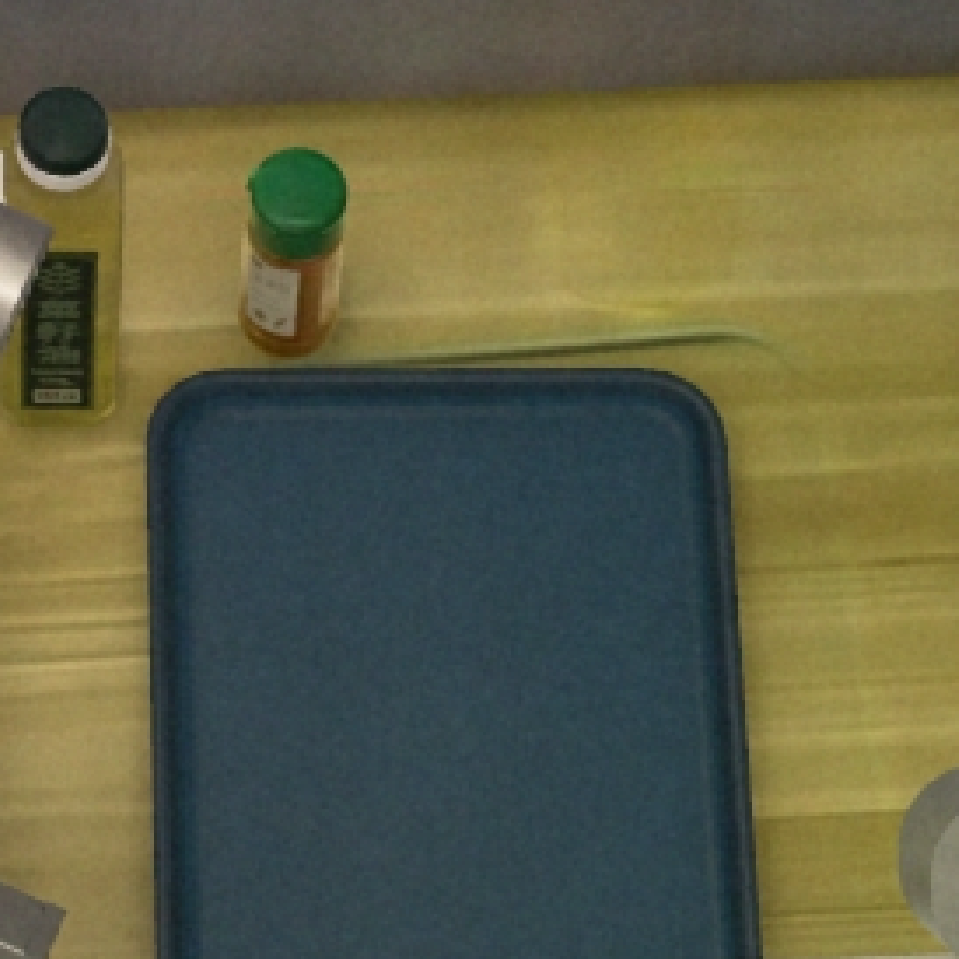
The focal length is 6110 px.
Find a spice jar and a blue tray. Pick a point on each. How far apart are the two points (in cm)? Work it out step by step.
Spice jar: at (302, 320), depth: about 226.3 cm
Blue tray: at (383, 722), depth: about 222.2 cm
Offset in the image plane: about 15.0 cm
Depth offset = 226.3 - 222.2 = 4.1 cm
Distance = sqrt(offset in the image plane^2 + depth offset^2) = sqrt(15.0^2 + 4.1^2) = 15.6 cm
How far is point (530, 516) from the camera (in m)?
2.260
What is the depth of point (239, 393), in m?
2.274
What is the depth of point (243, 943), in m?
2.183
